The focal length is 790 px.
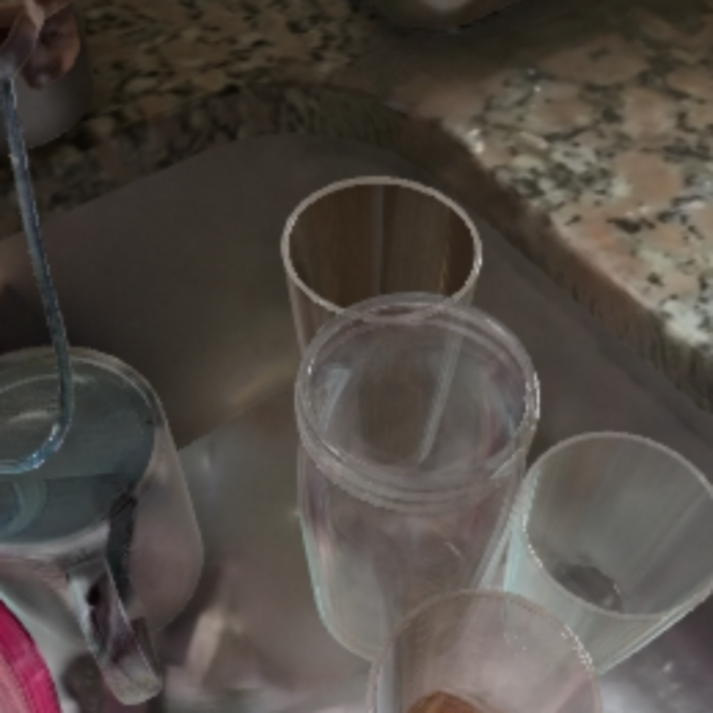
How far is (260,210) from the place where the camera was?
0.345m

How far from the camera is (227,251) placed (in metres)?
0.350

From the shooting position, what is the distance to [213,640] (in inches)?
12.02

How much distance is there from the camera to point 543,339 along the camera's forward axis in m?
0.299

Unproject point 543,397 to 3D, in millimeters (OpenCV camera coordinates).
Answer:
(75, 19, 312)

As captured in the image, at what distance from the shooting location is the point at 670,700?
0.285 meters

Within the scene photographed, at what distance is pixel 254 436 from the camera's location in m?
0.369

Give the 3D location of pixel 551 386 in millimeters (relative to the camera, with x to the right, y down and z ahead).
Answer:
(77, 14, 305)

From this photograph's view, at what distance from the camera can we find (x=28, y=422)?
0.267 m

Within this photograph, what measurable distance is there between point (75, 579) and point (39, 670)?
1.10 inches

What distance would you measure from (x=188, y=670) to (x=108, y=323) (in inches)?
5.48

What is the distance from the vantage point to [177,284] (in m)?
0.343
